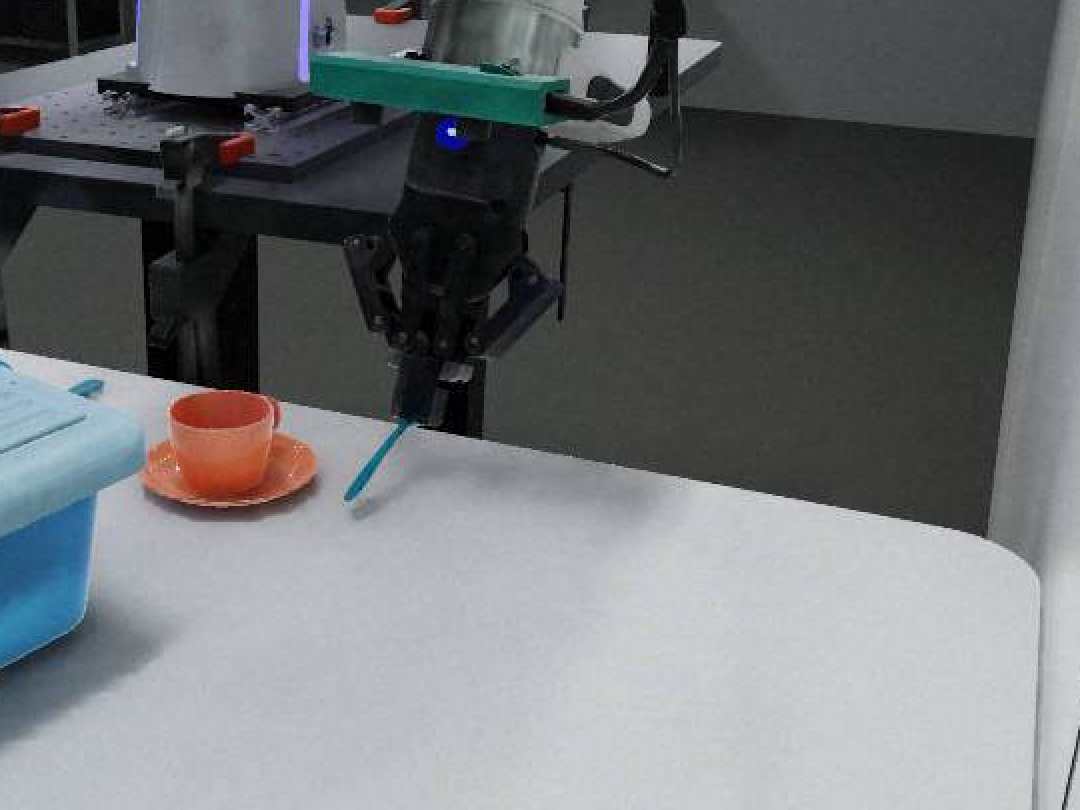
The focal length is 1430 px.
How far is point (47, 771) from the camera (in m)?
0.560
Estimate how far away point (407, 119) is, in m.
1.155
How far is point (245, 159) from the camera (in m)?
0.990
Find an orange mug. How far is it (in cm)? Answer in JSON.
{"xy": [227, 463], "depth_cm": 76.6}
